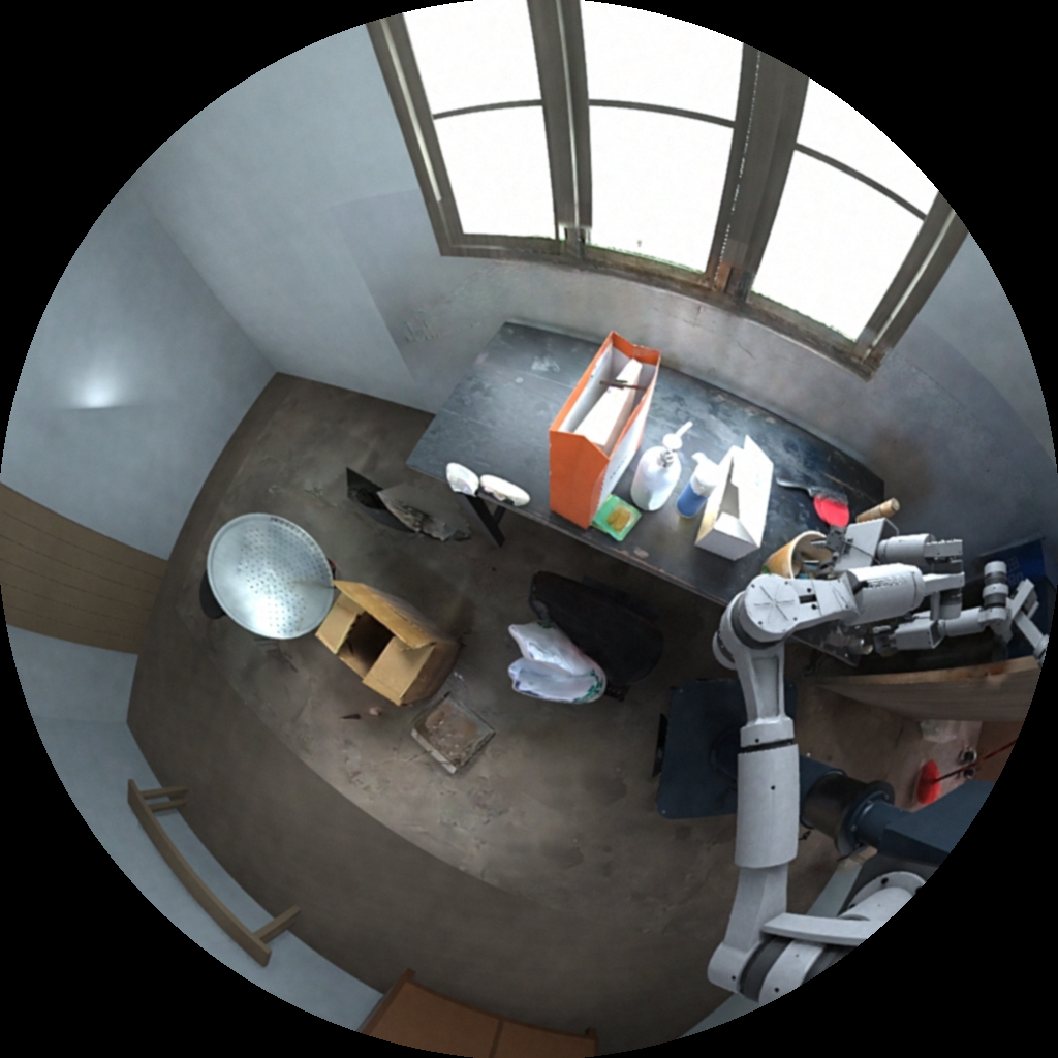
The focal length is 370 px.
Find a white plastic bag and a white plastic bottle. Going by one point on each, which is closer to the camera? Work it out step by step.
White plastic bag: pixel (576, 680), depth: about 98.2 cm
White plastic bottle: pixel (646, 484), depth: about 66.2 cm
Depths: 66.2 < 98.2
Closer to the camera: white plastic bottle
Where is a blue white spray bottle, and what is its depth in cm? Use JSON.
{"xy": [704, 489], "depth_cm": 61.6}
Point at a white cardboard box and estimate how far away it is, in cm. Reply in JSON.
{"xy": [734, 538], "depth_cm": 62.1}
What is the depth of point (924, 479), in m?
0.65
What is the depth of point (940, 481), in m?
0.60
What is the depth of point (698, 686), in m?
1.09
